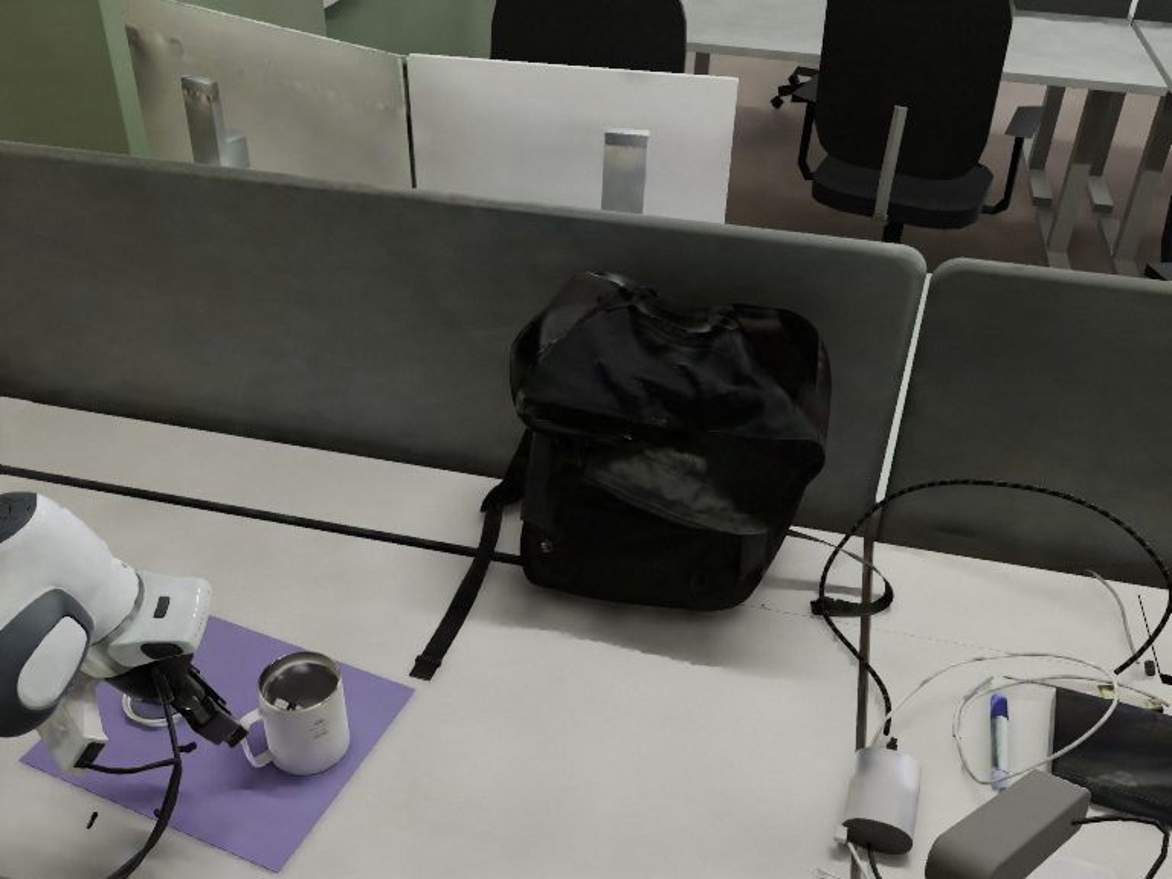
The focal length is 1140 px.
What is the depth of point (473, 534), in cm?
153.3
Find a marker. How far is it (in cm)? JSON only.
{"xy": [1000, 740], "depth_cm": 124.1}
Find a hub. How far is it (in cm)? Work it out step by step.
Location: (870, 788)
Edges: (871, 846), (896, 750)
Size in pixels = sqrt((896 - 871)^2 + (846 - 750)^2) = 99 px
Actual size ≈ 10.2 cm
Depth = focal length * actual size / size in pixels = 1140 * 10.2 / 99 = 117.5 cm
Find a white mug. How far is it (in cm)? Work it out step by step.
Location: (325, 727)
Edges: (284, 655), (299, 775)
Size in pixels = sqrt((299 - 284)^2 + (775 - 655)^2) = 121 px
Actual size ≈ 12.5 cm
Depth = focal length * actual size / size in pixels = 1140 * 12.5 / 121 = 117.8 cm
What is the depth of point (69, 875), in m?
1.097
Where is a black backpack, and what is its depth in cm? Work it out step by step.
Location: (653, 510)
Edges: (598, 271), (647, 605)
Size in pixels = sqrt((647 - 598)^2 + (605 - 271)^2) = 338 px
Actual size ≈ 40.7 cm
Depth = focal length * actual size / size in pixels = 1140 * 40.7 / 338 = 137.3 cm
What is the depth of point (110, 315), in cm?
166.8
